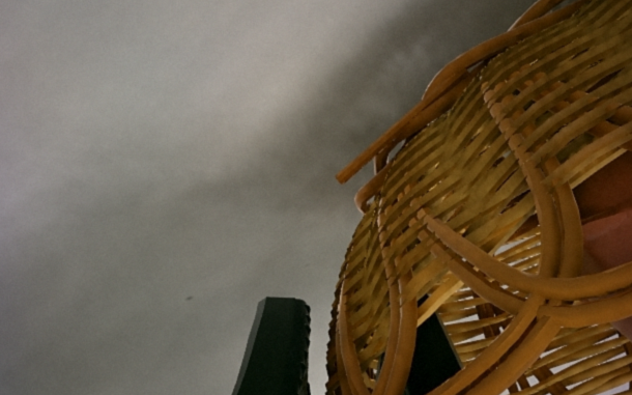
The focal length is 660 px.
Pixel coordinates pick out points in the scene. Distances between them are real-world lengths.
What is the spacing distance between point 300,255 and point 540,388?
0.210 feet

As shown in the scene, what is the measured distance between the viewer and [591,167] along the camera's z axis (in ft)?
0.223

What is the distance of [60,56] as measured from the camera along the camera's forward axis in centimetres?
9.7

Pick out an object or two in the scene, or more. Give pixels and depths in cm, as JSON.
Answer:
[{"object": "yellow wicker basket", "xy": [534, 91], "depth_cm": 7.7}]

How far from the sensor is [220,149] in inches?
4.99

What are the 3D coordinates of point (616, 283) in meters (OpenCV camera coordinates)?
(0.025, 0.007, 0.054)

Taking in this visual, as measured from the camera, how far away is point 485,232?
0.234ft

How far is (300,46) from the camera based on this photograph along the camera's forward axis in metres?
0.117

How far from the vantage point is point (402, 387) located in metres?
0.070

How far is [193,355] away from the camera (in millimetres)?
179

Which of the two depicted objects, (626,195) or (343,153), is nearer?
(626,195)

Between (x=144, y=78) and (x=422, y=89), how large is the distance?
0.062 metres

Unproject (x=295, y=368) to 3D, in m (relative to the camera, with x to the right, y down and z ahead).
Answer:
(-0.002, 0.020, 0.078)

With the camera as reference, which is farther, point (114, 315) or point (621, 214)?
point (114, 315)

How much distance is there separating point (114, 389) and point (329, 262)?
0.217ft

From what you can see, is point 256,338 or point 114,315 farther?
point 114,315

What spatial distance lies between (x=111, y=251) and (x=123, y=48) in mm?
49

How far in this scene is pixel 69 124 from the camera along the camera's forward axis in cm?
10.7
